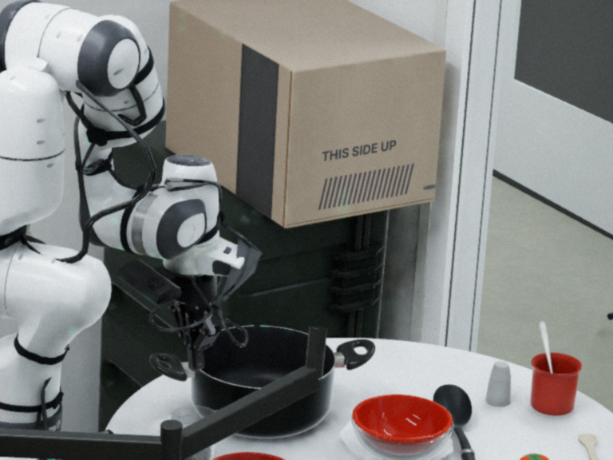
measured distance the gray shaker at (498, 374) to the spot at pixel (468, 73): 62 cm
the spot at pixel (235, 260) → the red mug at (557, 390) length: 71 cm
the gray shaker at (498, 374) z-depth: 375 cm
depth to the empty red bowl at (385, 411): 363 cm
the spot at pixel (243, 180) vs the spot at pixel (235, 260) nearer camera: The spot at pixel (235, 260)
